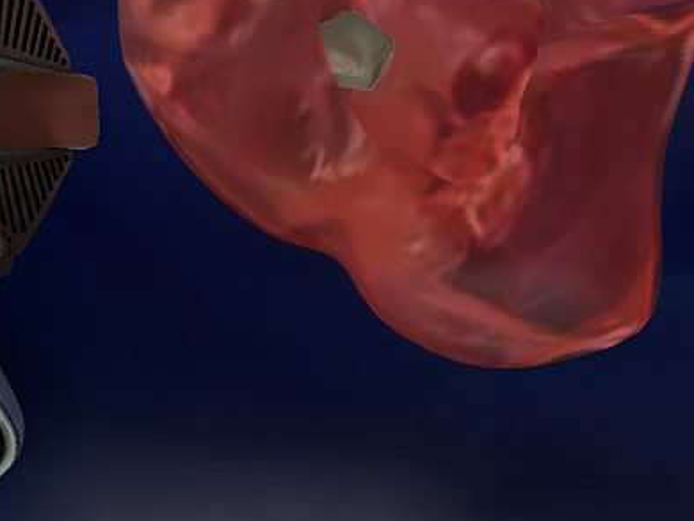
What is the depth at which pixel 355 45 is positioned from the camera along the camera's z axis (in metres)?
0.252

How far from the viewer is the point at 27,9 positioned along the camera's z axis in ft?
0.520

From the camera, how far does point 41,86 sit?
0.178 meters

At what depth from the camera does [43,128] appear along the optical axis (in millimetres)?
180

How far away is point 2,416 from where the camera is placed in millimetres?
248

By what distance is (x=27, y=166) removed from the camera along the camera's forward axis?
0.165 meters

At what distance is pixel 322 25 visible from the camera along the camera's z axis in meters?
0.256
